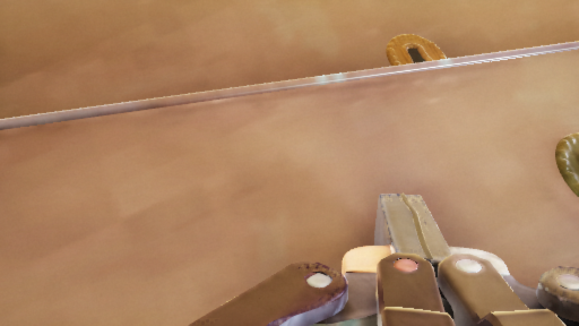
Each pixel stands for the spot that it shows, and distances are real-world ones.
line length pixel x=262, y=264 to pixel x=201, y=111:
6.2 cm
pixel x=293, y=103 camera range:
21.7 cm
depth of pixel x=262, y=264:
17.4 cm
